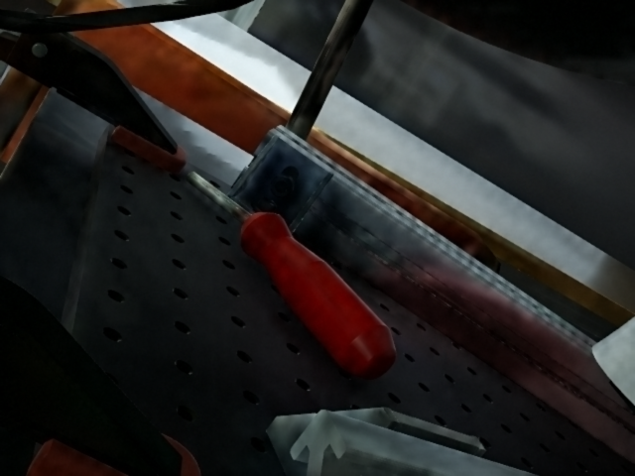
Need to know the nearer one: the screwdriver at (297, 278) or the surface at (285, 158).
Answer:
screwdriver at (297, 278)
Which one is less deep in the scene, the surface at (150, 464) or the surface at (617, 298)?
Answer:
surface at (150, 464)
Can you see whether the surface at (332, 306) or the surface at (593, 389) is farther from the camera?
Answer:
surface at (593, 389)
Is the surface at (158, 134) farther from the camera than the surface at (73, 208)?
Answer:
Yes.
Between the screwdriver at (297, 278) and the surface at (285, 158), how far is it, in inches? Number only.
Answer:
4.7
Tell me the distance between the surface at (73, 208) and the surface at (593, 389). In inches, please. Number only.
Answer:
12.0
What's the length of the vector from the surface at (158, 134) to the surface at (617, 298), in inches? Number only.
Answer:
38.4
